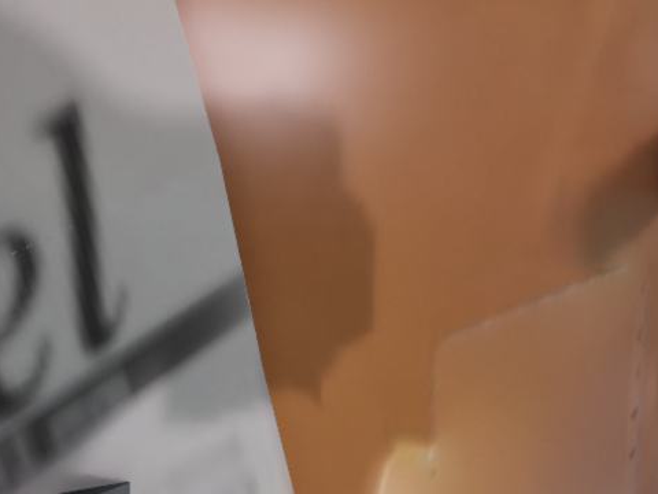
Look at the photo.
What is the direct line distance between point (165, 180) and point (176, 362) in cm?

2.7 cm.

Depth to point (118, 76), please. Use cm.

10.8 cm.

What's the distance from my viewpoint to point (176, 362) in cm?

12.2 cm.

